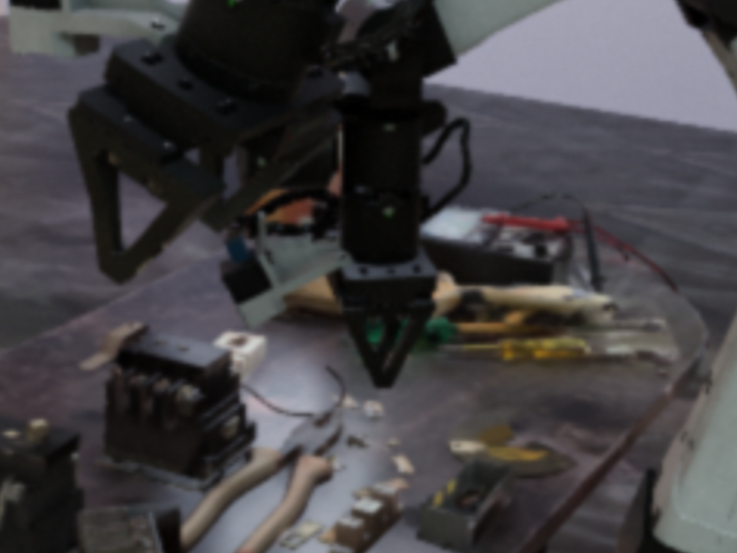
deeper object, the pliers at pixel (x=315, y=470) vs point (x=346, y=358): point (x=346, y=358)
which nearer point (x=673, y=380) or the black contactor at pixel (x=194, y=445): the black contactor at pixel (x=194, y=445)
point (x=698, y=293) z-depth: 278.5 cm
closer: point (x=430, y=228) or point (x=306, y=427): point (x=306, y=427)
